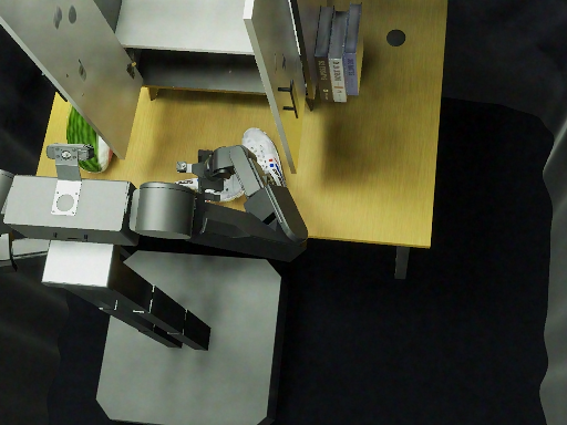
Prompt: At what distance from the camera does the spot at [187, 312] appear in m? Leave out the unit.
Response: 2.33

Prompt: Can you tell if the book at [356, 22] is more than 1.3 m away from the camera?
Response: Yes.

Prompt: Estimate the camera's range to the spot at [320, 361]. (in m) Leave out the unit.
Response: 2.81

